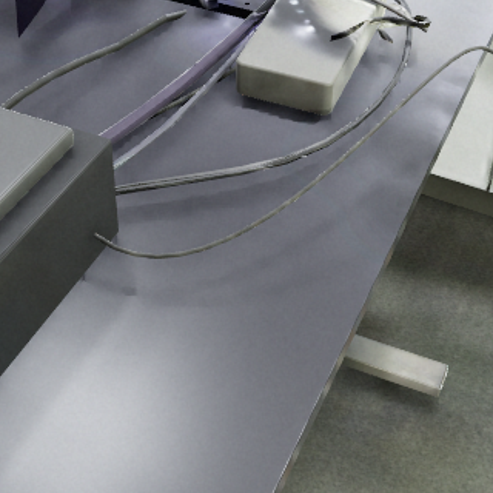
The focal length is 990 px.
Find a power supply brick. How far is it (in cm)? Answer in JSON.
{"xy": [328, 3], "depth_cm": 100.4}
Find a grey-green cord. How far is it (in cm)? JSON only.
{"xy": [100, 54], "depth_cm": 97.2}
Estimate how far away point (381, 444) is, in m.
1.809
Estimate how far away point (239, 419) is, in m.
0.661
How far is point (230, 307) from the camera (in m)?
0.741
